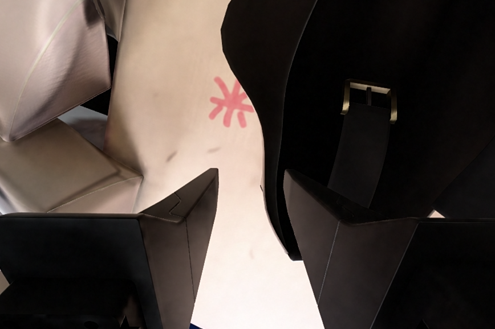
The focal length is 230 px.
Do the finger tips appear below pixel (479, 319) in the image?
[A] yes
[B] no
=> B
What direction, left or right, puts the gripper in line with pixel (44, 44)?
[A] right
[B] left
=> B
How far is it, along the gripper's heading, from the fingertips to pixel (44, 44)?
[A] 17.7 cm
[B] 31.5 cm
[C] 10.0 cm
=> C
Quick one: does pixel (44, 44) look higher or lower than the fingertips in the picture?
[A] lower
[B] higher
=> B
